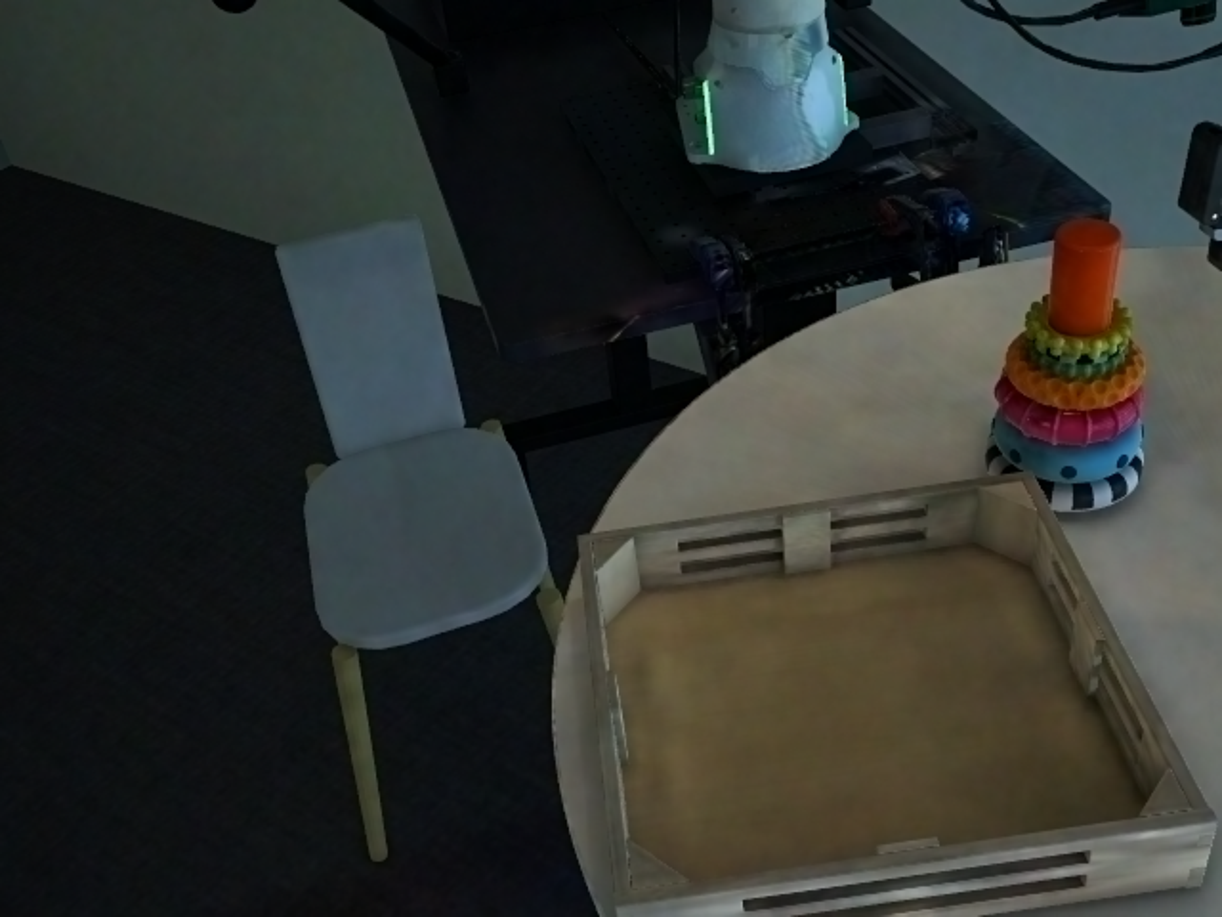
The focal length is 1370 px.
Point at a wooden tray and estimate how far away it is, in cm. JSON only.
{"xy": [934, 728], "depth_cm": 79.8}
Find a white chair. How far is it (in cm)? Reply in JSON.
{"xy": [472, 530], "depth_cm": 194.2}
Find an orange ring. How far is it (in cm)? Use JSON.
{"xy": [1093, 388], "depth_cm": 87.7}
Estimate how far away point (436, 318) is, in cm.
202.7
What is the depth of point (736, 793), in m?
0.78
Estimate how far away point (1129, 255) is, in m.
1.18
